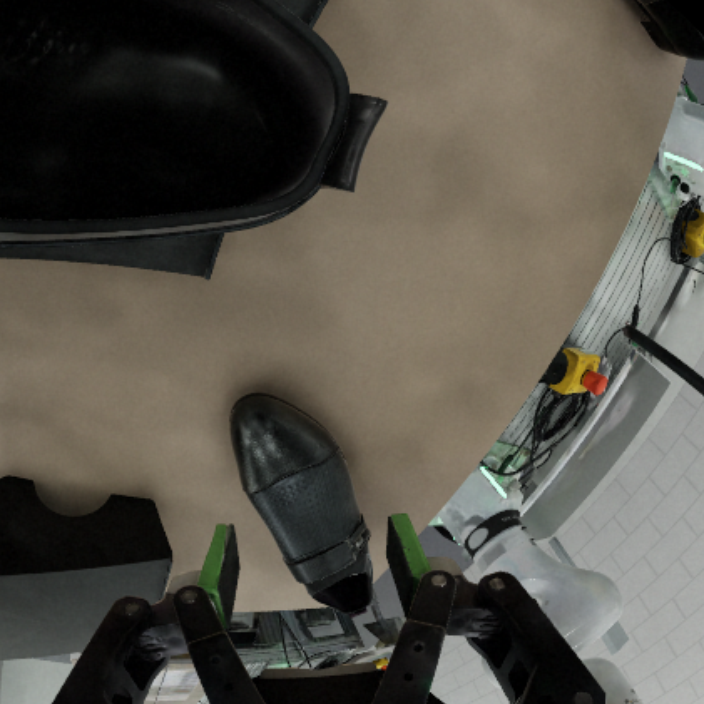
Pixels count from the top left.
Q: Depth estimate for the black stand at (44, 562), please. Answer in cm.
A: 18.3 centimetres
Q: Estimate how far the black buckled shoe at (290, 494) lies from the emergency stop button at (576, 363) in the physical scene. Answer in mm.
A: 524 millimetres
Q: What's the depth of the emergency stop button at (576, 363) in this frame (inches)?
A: 22.2 inches
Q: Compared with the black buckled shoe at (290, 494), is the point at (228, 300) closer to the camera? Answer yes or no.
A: Yes
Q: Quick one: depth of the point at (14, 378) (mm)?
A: 196 millimetres
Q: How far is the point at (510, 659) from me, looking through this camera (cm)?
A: 7.6 centimetres
